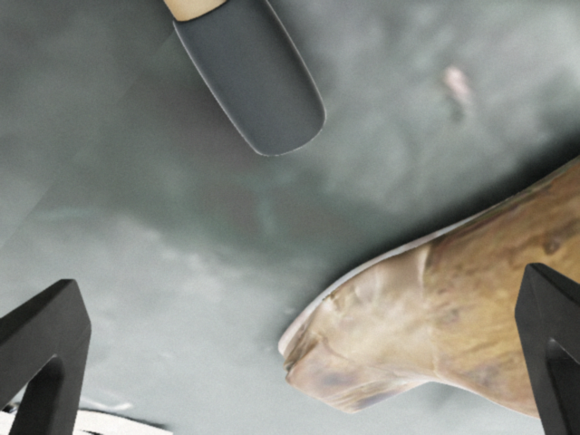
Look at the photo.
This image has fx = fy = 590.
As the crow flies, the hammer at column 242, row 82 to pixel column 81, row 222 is 0.13 m.
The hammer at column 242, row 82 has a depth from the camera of 0.20 m.
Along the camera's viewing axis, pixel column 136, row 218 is 0.28 m out.
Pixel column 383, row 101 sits 0.24 m from the camera.
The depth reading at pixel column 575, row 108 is 0.24 m.
